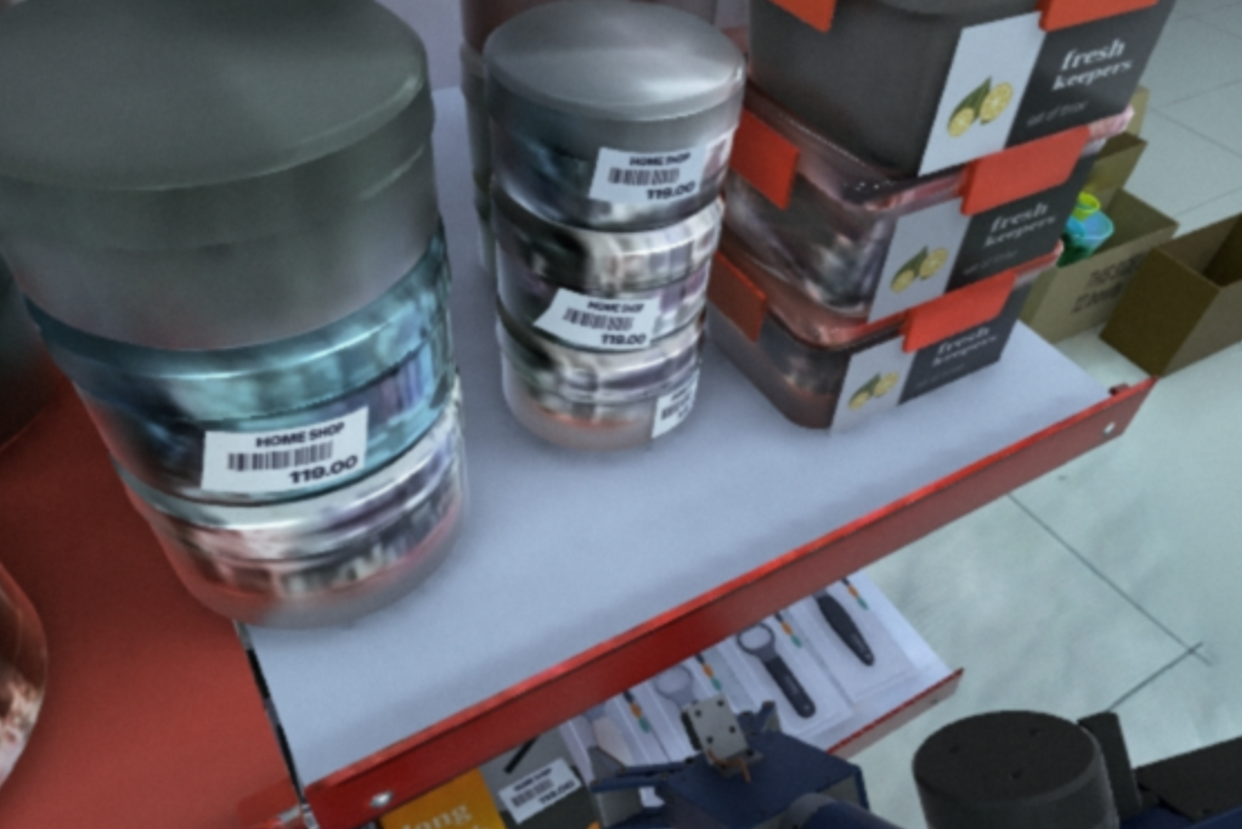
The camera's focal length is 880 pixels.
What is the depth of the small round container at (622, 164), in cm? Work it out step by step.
True size ≈ 9.9 cm
Opposite edges: (489, 116), (741, 116)
Apparent size = 741 - 489 = 252 px
Distance from the camera = focal length × true size / apparent size = 880 × 9.9 / 252 = 34.6 cm
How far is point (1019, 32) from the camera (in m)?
0.34
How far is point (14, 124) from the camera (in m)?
0.23
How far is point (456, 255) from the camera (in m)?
0.57
